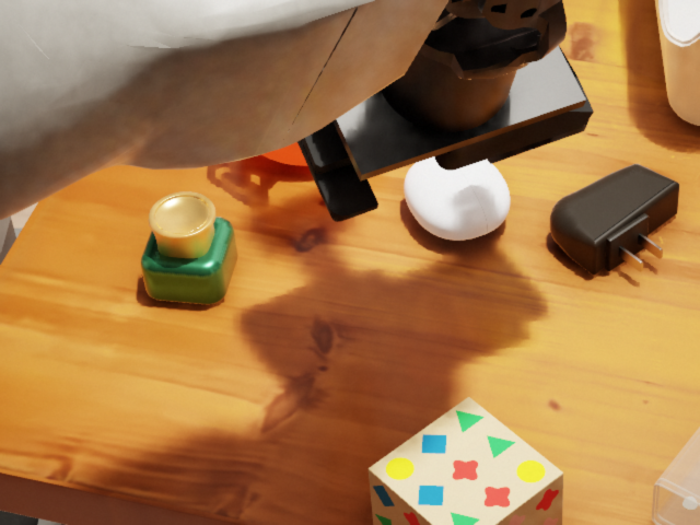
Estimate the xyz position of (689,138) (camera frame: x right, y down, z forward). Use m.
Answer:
(0.172, -0.063, 0.954)

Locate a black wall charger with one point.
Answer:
[620,201]

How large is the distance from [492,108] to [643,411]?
0.16 meters

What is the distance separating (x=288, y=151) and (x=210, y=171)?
46 millimetres

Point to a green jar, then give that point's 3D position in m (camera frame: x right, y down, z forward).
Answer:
(173, 249), at (-0.082, -0.006, 0.878)

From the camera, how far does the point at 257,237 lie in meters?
0.92

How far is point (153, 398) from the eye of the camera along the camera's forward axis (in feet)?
2.80

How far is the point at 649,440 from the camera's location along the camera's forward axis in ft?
2.68

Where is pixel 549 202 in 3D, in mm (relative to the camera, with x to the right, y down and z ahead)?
(98, -29, 927)

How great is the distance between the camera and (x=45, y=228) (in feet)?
3.08

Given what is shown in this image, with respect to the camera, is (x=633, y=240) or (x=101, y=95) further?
(x=633, y=240)

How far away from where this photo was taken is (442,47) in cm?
71.1

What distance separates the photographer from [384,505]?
2.469 ft

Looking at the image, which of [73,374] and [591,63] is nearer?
[73,374]

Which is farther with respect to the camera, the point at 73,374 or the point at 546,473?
the point at 73,374

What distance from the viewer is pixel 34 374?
34.21 inches

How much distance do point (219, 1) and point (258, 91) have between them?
41 millimetres

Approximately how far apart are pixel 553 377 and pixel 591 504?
0.07 meters

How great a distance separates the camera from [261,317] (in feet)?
2.90
